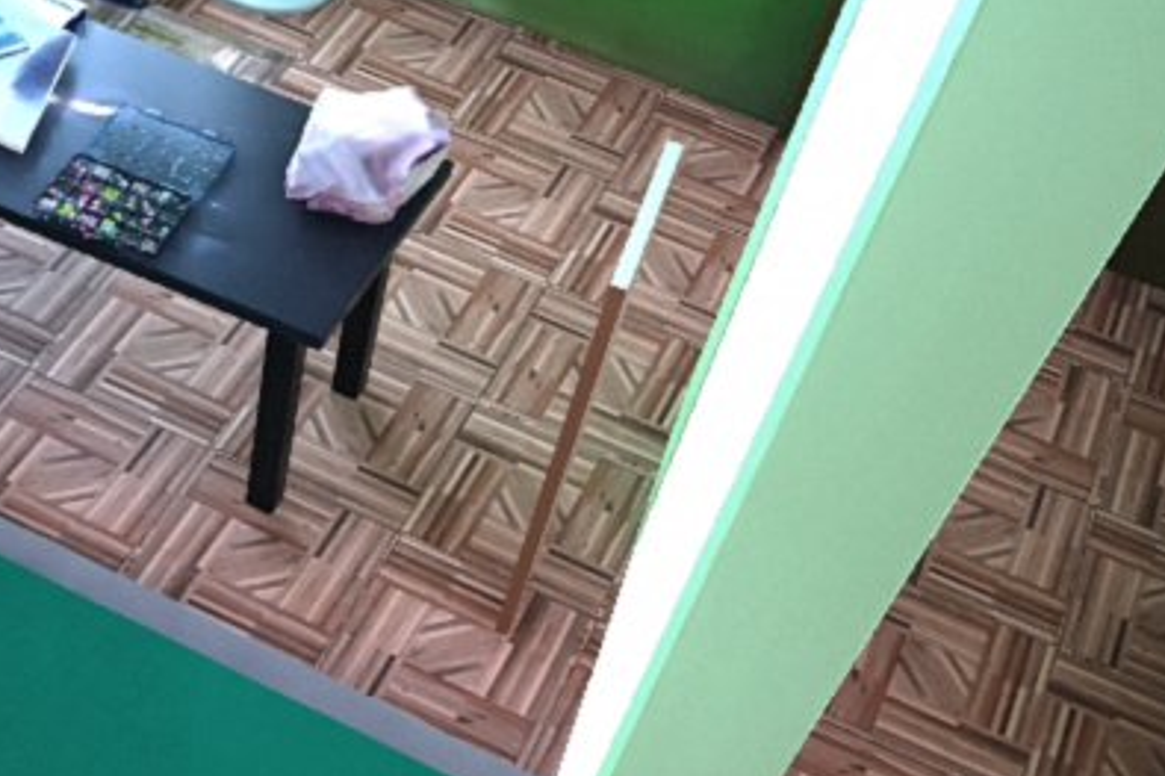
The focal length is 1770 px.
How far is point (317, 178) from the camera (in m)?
2.315
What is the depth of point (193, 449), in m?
2.657
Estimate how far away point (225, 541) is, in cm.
255.7
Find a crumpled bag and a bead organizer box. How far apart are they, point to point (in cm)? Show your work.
Crumpled bag: pixel (373, 166), depth ~ 229.5 cm
Bead organizer box: pixel (125, 160), depth ~ 238.1 cm
Offset across the image ~ 33.2 cm
Depth offset = 238.1 - 229.5 = 8.6 cm
Straight-line distance = sqrt(offset across the image**2 + depth offset**2) = sqrt(33.2**2 + 8.6**2) = 34.3 cm
